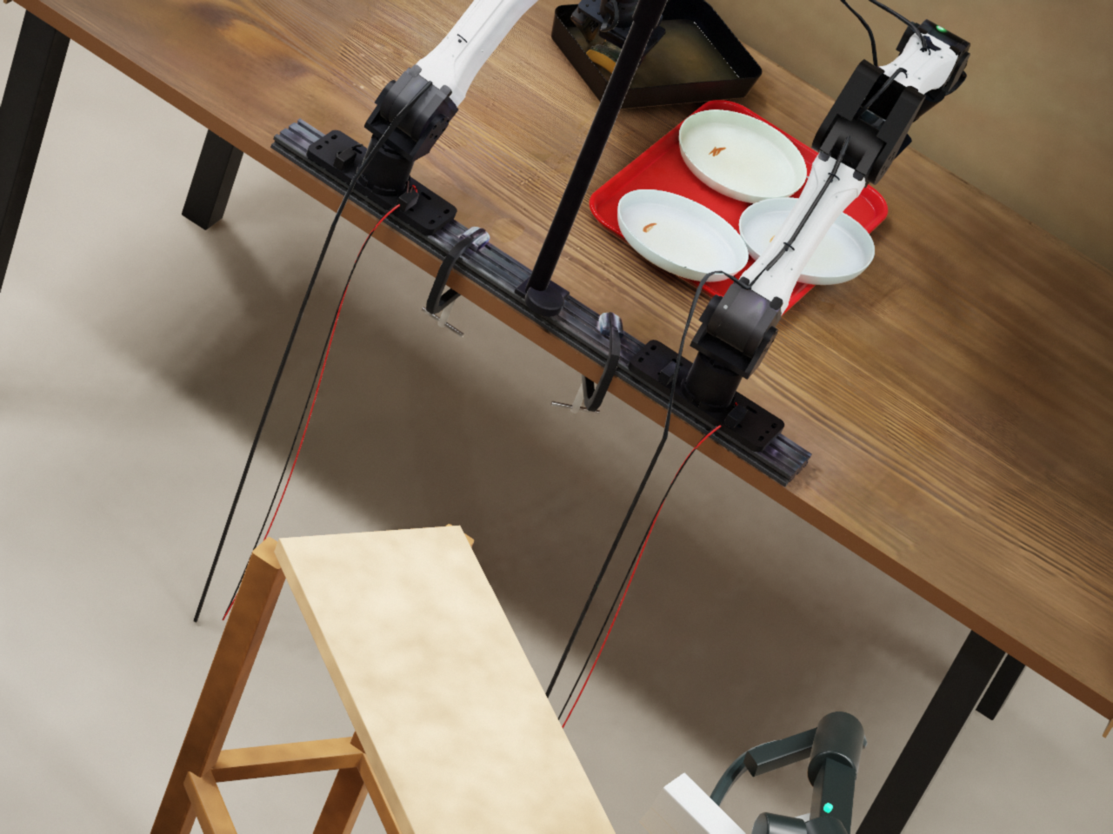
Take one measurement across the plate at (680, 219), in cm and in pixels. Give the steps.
True span ≈ 18.2 cm
Edge pixels: (618, 205), (743, 267)
Span in the image = sqrt((743 - 618)^2 + (267 - 205)^2) = 140 px
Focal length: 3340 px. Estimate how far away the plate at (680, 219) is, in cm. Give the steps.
Depth = focal length * true span / span in the image = 3340 * 18.2 / 140 = 434.2 cm
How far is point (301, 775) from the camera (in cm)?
450.5
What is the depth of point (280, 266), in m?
5.29
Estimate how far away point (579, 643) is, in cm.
486.8
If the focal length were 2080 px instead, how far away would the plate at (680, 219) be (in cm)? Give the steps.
Depth = focal length * true span / span in the image = 2080 * 18.2 / 140 = 270.4 cm
